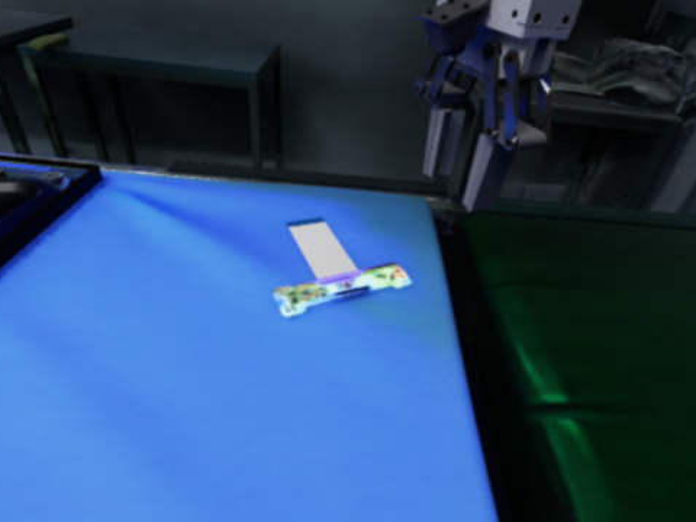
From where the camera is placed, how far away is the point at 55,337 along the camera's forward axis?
0.310 metres

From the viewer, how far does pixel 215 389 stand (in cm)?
28.4

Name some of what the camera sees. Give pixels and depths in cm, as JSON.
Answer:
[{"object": "circuit board", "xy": [316, 250], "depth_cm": 40.4}]

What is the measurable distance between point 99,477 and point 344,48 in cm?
169.4

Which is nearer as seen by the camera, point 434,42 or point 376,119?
point 434,42

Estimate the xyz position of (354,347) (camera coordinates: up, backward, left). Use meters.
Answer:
(-0.062, -0.316, -0.006)

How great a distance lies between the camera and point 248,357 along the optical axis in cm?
30.7

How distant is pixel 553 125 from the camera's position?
5.891 ft

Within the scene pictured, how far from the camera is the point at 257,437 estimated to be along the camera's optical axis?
0.259 meters

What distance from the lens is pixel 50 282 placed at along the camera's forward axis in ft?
1.156

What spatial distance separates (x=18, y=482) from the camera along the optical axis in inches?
9.20

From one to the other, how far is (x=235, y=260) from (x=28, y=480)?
0.200 metres

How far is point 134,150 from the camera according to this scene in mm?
1936

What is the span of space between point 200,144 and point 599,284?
1792 millimetres

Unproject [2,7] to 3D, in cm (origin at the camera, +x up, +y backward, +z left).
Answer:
(88.4, -163.7, 119.9)

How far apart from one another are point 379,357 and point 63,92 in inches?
78.89

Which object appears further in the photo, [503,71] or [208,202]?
[208,202]

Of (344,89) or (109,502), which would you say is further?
(344,89)
